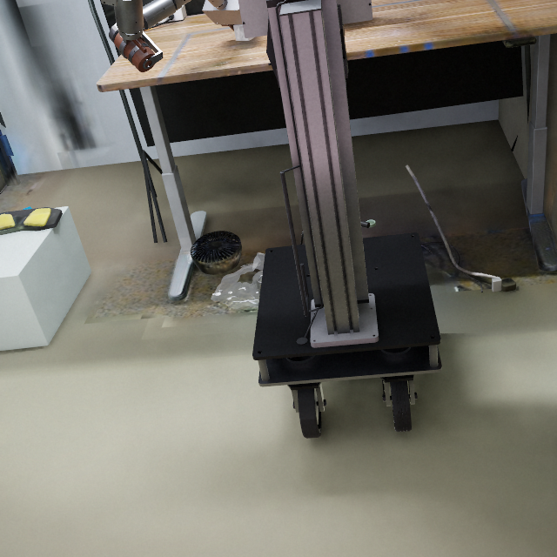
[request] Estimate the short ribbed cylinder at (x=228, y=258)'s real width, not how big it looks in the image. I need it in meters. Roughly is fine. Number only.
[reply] 0.2
